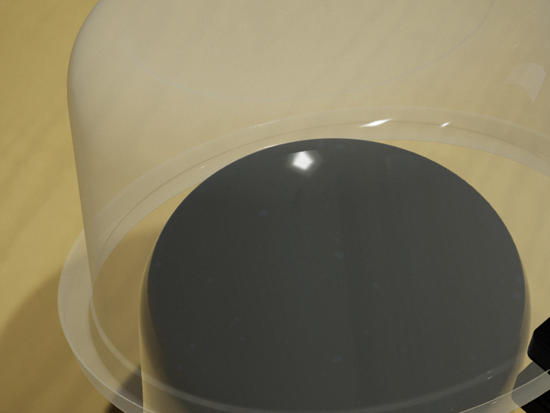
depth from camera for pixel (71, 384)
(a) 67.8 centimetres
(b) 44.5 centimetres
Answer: a
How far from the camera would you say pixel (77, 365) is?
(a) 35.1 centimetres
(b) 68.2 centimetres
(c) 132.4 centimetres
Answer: b
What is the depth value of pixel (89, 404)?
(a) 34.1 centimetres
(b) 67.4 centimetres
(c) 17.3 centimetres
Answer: b
